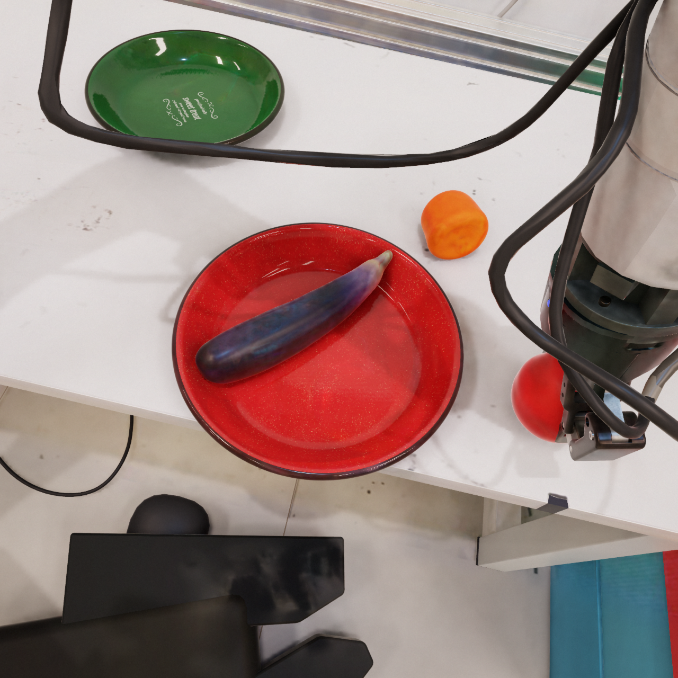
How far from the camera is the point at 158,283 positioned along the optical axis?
0.456 metres

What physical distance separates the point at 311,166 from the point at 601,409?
0.448 m

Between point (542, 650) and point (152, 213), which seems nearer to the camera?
point (152, 213)

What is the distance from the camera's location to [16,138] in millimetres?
530

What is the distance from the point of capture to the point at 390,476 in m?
0.928

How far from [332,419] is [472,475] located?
12.5cm

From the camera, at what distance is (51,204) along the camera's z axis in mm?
489

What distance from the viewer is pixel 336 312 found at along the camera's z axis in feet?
1.371

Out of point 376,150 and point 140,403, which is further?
point 376,150

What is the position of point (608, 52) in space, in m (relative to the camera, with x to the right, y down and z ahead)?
(0.441, -0.469, 0.775)

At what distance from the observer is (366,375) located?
425mm

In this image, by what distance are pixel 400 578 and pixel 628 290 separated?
775mm

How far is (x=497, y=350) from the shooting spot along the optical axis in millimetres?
457

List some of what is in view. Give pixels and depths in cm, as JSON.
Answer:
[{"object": "purple eggplant", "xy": [234, 349], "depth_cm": 37.7}]

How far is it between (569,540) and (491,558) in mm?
251

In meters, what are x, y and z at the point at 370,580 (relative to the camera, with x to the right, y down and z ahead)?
(0.056, 0.426, 0.836)

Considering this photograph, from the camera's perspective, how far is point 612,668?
0.657 metres

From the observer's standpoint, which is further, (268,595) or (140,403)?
(268,595)
